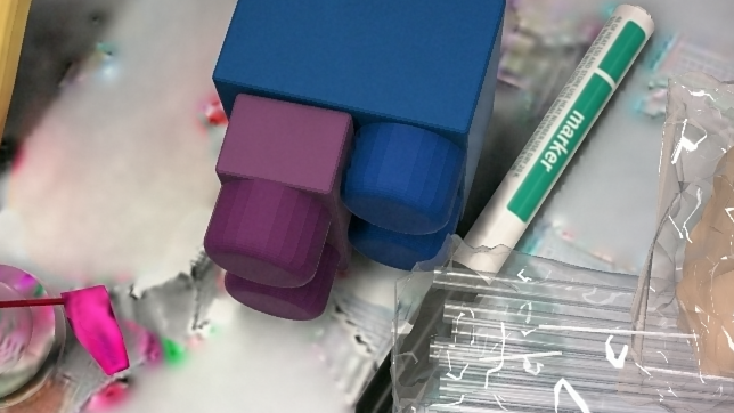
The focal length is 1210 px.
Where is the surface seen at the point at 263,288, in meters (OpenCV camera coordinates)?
(-0.027, 0.021, 0.310)

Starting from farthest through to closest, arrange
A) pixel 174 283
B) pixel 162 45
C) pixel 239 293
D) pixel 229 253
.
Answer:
pixel 162 45 > pixel 174 283 > pixel 239 293 > pixel 229 253

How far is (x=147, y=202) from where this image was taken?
0.351m

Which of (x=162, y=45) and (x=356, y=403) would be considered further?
(x=162, y=45)

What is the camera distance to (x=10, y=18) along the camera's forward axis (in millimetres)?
328

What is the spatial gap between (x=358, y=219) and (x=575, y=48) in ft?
0.302

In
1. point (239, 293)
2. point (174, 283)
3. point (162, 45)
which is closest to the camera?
point (239, 293)

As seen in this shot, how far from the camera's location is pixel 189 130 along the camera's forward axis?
1.174ft

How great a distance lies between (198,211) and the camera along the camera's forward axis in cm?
34.9

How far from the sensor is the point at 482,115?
0.318 metres

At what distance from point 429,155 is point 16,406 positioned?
138 millimetres

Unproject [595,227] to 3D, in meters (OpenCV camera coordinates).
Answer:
(0.064, 0.006, 0.342)

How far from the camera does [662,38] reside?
361mm

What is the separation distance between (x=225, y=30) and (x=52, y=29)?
54 millimetres

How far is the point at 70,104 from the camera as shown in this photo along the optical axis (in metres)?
0.363

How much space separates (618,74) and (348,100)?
9.7cm

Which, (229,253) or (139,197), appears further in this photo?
(139,197)

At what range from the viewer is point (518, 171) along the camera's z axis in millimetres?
336

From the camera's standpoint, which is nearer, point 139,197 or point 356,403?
point 356,403

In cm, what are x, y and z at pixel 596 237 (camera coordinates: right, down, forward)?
(6.5, 0.9, 34.0)

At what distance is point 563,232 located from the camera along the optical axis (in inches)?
13.45

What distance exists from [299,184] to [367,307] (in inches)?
2.54

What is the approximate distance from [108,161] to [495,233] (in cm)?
11.6
